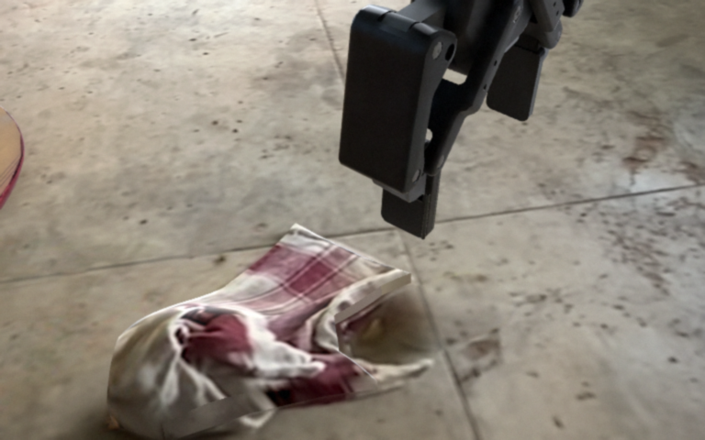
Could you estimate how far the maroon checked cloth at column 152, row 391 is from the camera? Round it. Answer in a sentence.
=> Along the camera's viewing axis, the maroon checked cloth at column 152, row 391 is 62 cm out.
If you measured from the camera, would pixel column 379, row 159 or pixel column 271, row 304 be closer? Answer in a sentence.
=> Of pixel column 379, row 159 and pixel column 271, row 304, the camera is closer to pixel column 379, row 159.
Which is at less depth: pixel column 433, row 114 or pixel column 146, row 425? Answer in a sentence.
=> Out of pixel column 433, row 114 and pixel column 146, row 425, closest to the camera is pixel column 433, row 114.
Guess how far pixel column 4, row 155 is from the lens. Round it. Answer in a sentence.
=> The range from the camera to pixel column 4, row 155 is 97 cm.
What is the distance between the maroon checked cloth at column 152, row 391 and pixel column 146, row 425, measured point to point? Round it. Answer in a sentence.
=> The maroon checked cloth at column 152, row 391 and pixel column 146, row 425 sit about 3 cm from each other.
